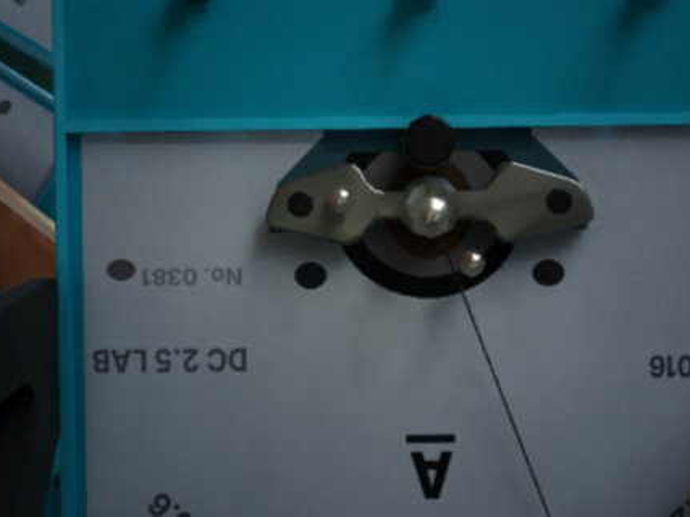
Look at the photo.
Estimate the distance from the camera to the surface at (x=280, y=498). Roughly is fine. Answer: 13 cm
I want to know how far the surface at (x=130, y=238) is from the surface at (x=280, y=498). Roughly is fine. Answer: 4 cm
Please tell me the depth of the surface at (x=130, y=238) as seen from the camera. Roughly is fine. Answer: 13 cm
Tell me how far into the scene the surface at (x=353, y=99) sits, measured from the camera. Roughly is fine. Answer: 13 cm
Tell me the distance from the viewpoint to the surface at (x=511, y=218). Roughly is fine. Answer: 12 cm
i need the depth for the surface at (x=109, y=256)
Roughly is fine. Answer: 13 cm
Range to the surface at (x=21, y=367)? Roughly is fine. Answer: 11 cm
